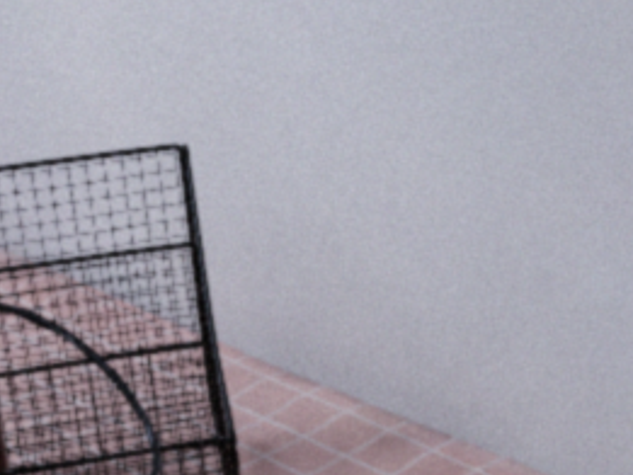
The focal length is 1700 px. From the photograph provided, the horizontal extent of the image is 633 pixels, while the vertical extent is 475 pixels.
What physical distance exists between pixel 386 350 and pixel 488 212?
0.586 feet

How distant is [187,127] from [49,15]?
19.3cm

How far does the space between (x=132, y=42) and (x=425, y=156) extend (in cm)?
33.4

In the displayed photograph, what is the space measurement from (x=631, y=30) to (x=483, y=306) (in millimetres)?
256

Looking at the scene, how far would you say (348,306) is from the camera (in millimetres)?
1304

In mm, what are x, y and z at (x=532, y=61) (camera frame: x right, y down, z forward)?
(137, -112, 1080)

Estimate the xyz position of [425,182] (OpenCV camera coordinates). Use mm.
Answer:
(77, -38, 1192)

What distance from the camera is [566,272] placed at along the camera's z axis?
3.672 ft

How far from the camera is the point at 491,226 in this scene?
115.8 centimetres

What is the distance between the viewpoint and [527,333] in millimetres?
1166

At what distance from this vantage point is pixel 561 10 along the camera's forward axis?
41.28 inches

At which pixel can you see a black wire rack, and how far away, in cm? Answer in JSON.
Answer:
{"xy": [219, 401], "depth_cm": 110.2}

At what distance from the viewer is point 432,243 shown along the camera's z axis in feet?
3.962

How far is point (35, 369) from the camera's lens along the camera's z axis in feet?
3.542

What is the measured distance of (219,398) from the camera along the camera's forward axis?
1102 mm
